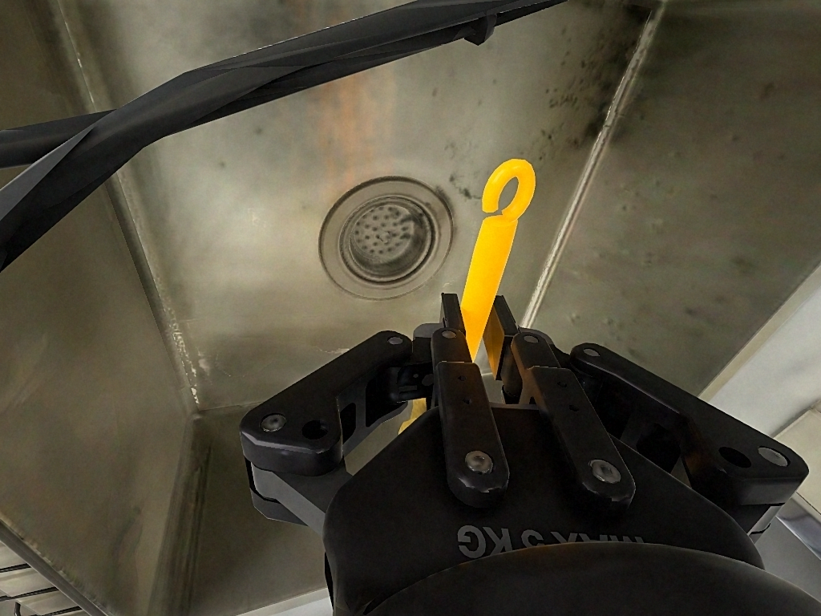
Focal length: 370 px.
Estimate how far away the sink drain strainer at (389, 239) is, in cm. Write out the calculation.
True size ≈ 7.7 cm
Edge pixels: (341, 239), (431, 239)
Apparent size = 431 − 341 = 90 px
Distance = focal length × true size / apparent size = 370 × 7.7 / 90 = 31.7 cm
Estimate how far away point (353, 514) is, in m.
0.069
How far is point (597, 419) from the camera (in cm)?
8.7
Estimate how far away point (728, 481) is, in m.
0.081
